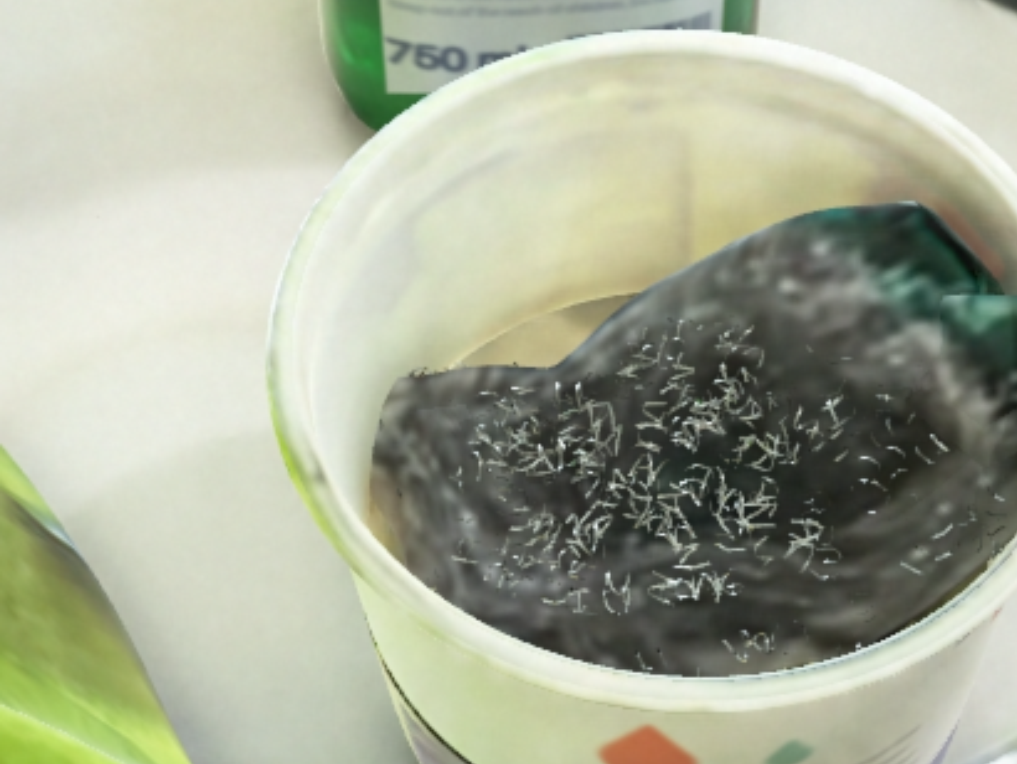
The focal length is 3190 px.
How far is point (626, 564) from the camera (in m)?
0.456
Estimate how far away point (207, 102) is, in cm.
57.1
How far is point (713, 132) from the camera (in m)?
0.488
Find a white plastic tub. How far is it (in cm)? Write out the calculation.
Location: (837, 750)
Endpoints: (288, 254), (996, 625)
Size in the image = sqrt((996 - 288)**2 + (625 - 254)**2) = 799 px
Physical size ~ 11.3 cm
Distance from the camera = focal length * physical size / size in the image = 3190 * 11.3 / 799 = 45.1 cm
